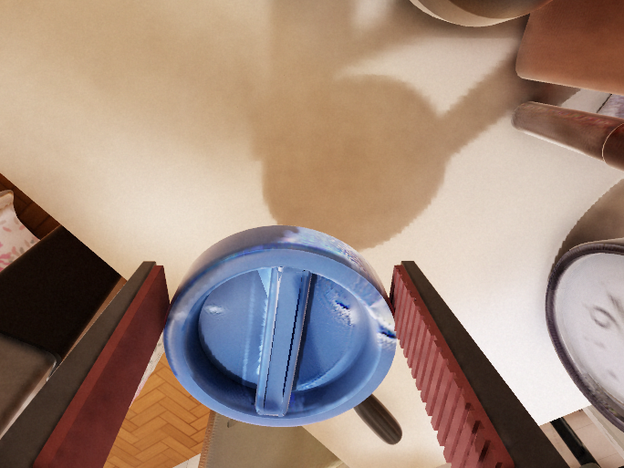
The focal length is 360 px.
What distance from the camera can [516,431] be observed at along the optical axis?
0.075 m

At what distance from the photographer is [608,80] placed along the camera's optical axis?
123mm

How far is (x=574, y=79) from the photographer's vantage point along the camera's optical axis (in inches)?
5.41

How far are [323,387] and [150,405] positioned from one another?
1881 millimetres

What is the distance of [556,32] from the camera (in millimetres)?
144

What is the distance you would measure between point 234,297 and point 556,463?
0.097 meters

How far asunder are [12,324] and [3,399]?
0.106m

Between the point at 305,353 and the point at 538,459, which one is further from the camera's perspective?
the point at 305,353

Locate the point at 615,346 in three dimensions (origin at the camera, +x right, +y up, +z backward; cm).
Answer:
(15.6, -5.8, -20.4)

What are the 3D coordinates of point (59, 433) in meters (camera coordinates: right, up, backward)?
(-0.051, -0.039, -0.067)

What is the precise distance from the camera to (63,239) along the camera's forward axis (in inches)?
25.00

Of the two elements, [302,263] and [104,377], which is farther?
[302,263]

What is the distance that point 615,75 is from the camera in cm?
12.0

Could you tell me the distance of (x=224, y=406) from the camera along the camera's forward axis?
0.142 m

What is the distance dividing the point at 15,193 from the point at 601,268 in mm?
1517

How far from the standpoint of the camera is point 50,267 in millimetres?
573

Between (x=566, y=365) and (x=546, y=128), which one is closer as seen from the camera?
(x=546, y=128)
